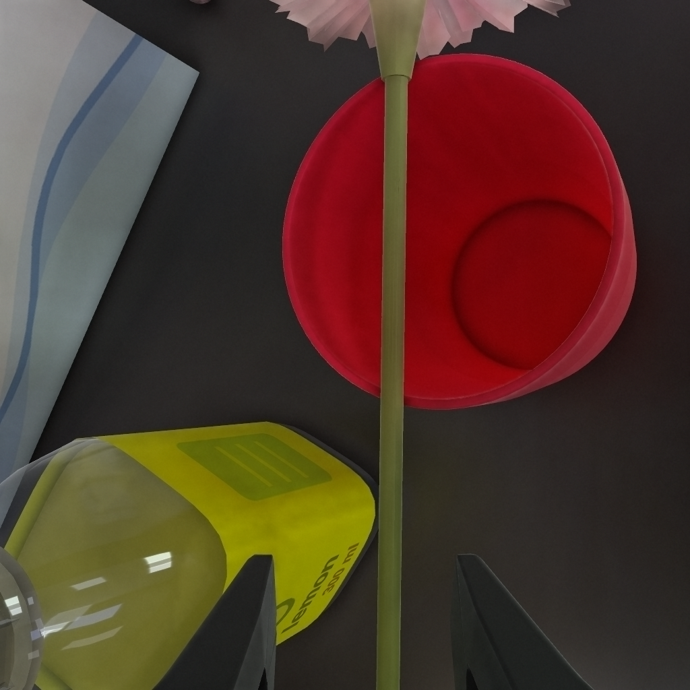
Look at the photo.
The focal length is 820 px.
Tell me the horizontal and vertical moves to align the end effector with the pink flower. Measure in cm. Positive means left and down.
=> -0.6, -6.2
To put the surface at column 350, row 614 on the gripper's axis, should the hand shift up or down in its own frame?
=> down
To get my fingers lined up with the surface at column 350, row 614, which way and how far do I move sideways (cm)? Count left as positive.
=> 0.1
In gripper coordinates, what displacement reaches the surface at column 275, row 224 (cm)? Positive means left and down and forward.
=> 2.7, 1.6, 18.6
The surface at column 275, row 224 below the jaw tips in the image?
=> no
